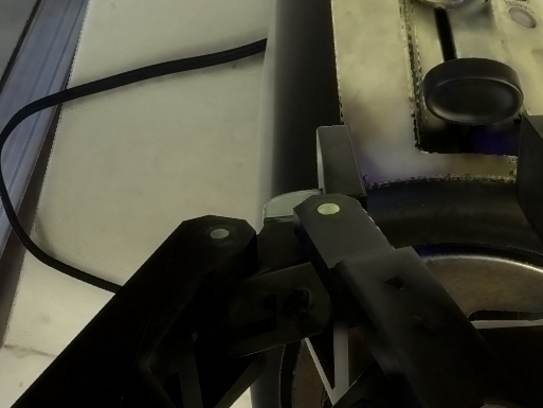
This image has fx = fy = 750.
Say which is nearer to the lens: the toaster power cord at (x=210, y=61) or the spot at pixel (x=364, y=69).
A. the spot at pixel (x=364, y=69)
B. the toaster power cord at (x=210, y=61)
A.

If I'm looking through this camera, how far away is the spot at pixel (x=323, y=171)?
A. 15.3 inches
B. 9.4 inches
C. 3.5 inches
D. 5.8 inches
D.

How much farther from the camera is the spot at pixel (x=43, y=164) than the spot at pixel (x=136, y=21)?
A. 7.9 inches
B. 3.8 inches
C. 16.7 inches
C.

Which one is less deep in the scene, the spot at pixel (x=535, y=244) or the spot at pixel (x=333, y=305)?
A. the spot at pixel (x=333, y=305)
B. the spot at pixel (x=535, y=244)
A.

